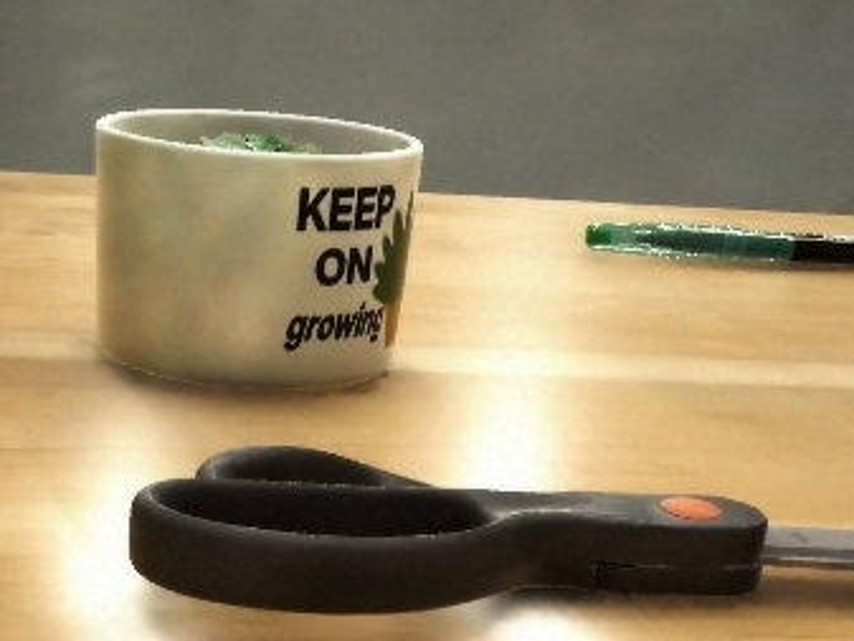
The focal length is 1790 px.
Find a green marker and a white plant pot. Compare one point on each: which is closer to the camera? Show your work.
Green marker: at (781, 249), depth ~ 63.0 cm
White plant pot: at (259, 290), depth ~ 41.2 cm
Compare the depths: 41.2 < 63.0
Closer: white plant pot
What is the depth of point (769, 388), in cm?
46.4
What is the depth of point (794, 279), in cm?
61.1
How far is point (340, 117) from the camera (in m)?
1.82
